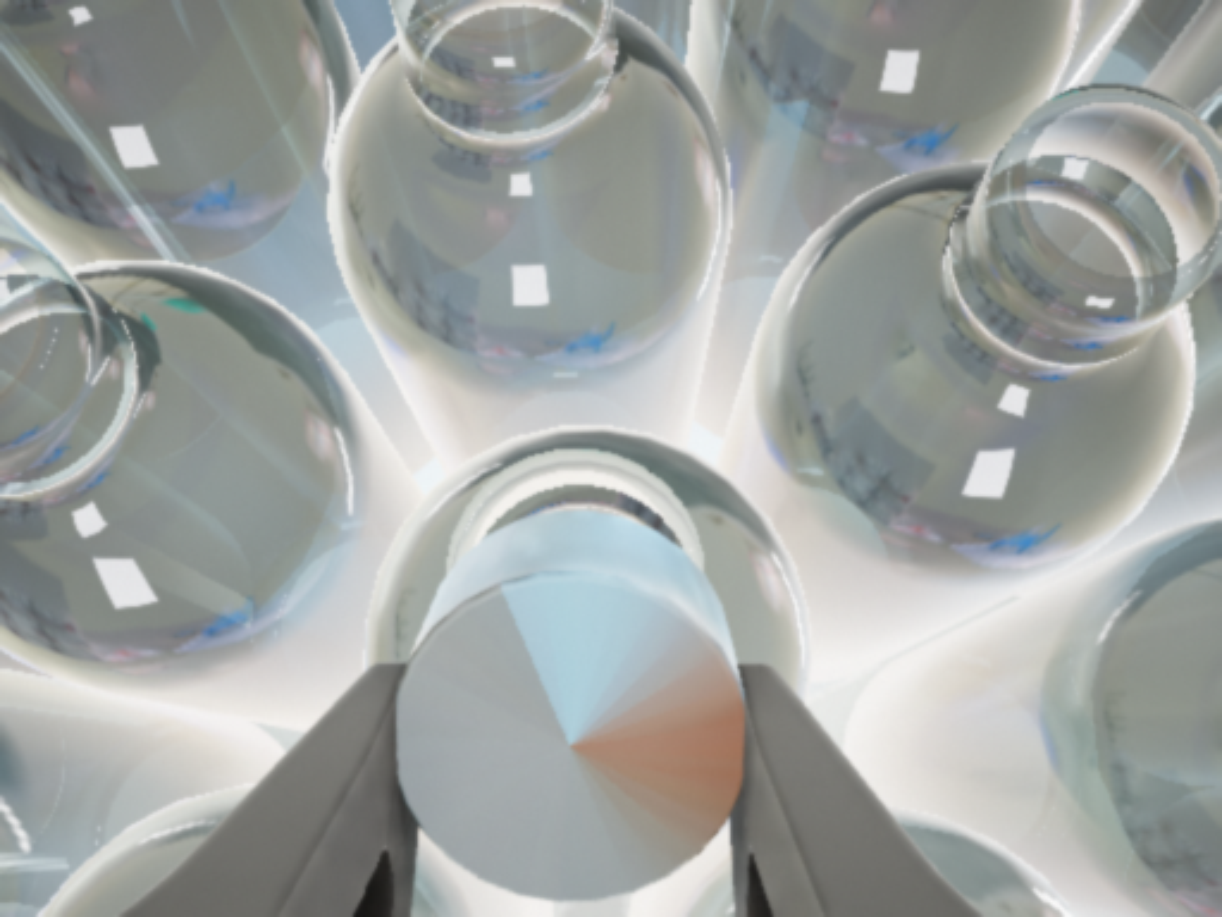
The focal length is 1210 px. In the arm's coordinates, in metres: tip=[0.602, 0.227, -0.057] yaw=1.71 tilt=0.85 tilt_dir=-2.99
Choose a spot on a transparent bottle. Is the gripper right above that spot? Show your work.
Transparent bottle: at (889, 364)
Going straight down, the gripper lands at: (584, 736)
Gap right in the picture ~ 0.038 m
Gap up in the picture ~ 0.046 m
Picture right, in the arm's axes = (cos(yaw), sin(yaw)) = (cos(1.71), sin(1.71)) = (-0.139, 0.990)
Picture up, in the arm's axes = (-sin(yaw), cos(yaw)) = (-0.990, -0.139)
Move = gap right * picture right + gap up * picture up = 0.038 * (-0.139, 0.990) + 0.046 * (-0.990, -0.139) = (-0.051, 0.031) m
Target = tip + move = (0.602, 0.227) + (-0.051, 0.031) = (0.551, 0.258) m
Length of the move = sqrt((-0.051)**2 + 0.031**2) = 0.060 m
Lined up (within 0.02 m)? 0.060 >= 0.02, so no
